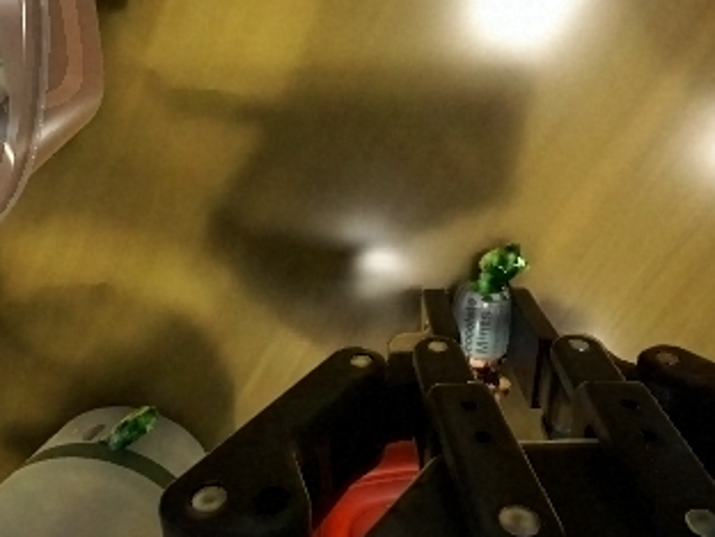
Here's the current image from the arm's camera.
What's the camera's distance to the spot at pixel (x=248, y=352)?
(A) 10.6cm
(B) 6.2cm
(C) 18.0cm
(C)

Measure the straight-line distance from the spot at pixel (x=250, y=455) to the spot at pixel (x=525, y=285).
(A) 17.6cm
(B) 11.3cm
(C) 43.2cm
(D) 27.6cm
(B)

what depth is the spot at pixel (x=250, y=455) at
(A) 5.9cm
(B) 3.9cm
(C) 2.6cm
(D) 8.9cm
(D)

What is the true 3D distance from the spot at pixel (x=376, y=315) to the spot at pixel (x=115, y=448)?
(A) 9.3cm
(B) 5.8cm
(A)

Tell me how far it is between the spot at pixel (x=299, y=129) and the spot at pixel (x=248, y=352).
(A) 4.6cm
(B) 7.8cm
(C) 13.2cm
(B)

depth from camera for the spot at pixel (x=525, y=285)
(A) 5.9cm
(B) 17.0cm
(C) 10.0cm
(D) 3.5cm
(B)

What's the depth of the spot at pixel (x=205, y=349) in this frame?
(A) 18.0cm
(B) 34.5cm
(A)

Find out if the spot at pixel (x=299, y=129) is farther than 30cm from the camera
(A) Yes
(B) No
(B)

